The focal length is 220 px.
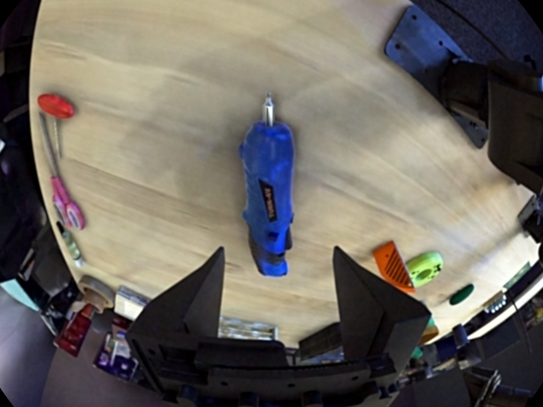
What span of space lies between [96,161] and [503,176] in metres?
0.613

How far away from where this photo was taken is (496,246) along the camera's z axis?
33.6 centimetres

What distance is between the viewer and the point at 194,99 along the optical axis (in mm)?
189

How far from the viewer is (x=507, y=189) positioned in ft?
0.789

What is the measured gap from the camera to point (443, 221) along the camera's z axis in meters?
0.282

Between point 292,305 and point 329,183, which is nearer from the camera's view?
point 329,183

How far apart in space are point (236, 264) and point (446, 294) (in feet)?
1.870

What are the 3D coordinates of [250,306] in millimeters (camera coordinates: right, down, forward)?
(-42, 209, 420)

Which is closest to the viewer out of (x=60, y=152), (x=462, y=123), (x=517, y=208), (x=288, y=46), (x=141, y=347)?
(x=141, y=347)

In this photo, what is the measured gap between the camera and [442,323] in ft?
1.997

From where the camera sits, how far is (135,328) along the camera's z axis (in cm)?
6.3

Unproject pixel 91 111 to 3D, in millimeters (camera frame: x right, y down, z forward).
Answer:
(-209, -109, 184)

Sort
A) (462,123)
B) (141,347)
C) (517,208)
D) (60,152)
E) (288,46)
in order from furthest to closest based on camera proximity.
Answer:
(517,208) > (60,152) > (462,123) > (288,46) > (141,347)

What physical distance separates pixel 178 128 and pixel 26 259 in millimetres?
1729

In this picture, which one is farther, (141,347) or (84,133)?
(84,133)

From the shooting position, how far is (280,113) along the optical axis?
0.657 feet

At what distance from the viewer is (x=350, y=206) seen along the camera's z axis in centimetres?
26.6

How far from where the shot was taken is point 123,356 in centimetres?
120.1

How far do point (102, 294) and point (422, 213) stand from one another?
66.6 centimetres

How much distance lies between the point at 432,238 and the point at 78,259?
2.224 feet

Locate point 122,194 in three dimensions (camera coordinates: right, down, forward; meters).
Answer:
(-0.200, -0.014, 0.255)

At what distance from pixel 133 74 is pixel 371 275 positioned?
26.1 cm
